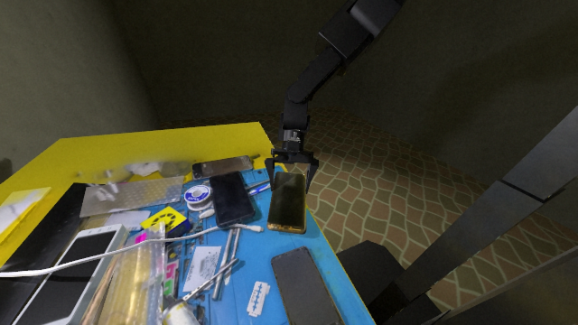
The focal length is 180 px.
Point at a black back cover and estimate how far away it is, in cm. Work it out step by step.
Pixel: (303, 293)
Edge pixels: (283, 303), (324, 283)
Apparent span = sqrt((324 - 283)^2 + (303 - 283)^2) = 46 px
Real span: about 7.3 cm
Depth = focal length * real span / apparent span = 180 * 7.3 / 46 = 28.6 cm
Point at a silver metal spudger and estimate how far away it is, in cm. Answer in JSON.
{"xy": [213, 281], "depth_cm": 28.7}
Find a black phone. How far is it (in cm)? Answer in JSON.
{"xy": [226, 208], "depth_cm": 38.7}
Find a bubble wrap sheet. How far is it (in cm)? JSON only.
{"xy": [107, 202], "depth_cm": 38.9}
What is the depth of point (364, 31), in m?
0.399
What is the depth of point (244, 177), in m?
0.506
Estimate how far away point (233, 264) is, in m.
0.306
